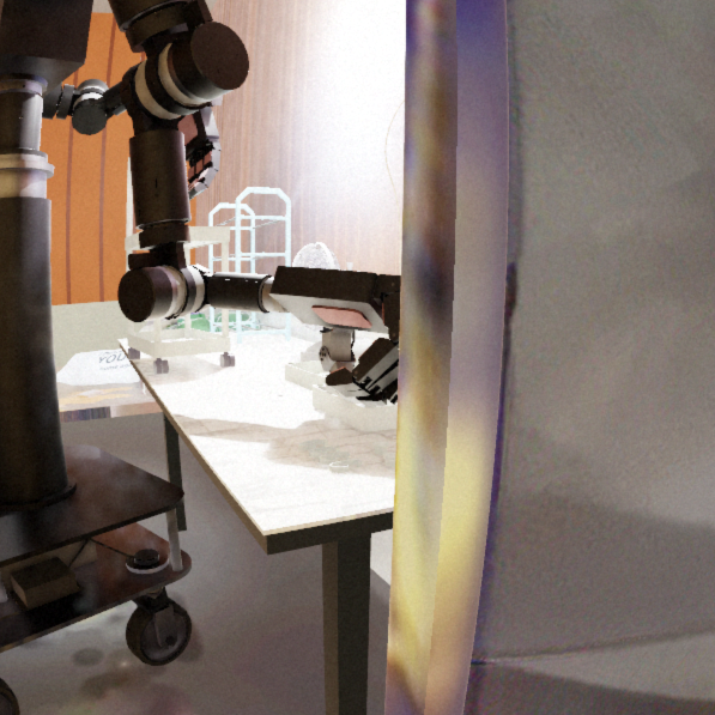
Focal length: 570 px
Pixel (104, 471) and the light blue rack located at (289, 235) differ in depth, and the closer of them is pixel (104, 471).
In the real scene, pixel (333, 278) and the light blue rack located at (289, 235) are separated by 35.8 in, point to point.
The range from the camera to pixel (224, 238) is 41.4 in.
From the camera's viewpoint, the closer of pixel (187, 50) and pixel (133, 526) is pixel (187, 50).
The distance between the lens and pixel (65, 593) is 34.3 in.
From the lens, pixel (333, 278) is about 25.6 in away.
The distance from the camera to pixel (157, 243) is 27.5 in.
